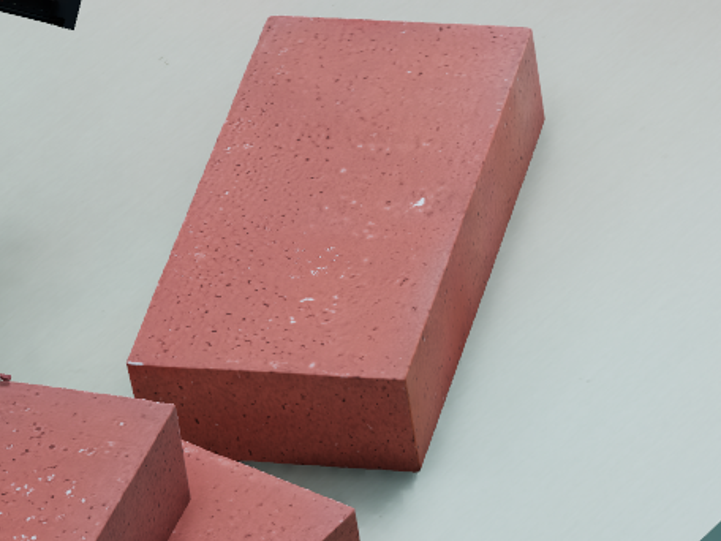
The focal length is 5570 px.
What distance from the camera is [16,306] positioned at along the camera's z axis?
236.9 cm

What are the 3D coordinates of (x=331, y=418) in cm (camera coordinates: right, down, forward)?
(-1.2, 5.9, 223.8)

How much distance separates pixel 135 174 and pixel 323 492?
0.244 m

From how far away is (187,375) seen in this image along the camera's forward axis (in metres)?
2.242

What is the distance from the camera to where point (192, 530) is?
215.8cm

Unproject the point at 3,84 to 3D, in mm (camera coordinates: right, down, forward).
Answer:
(-160, -83, 2499)

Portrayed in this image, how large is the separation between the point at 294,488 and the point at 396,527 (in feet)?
0.219

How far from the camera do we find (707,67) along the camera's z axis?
7.988 ft

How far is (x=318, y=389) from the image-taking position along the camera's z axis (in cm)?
223.0

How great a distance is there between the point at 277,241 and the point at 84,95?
0.217 metres

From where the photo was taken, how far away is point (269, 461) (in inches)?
89.04

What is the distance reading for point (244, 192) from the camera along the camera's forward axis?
2.326 meters

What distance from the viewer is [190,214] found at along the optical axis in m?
2.319
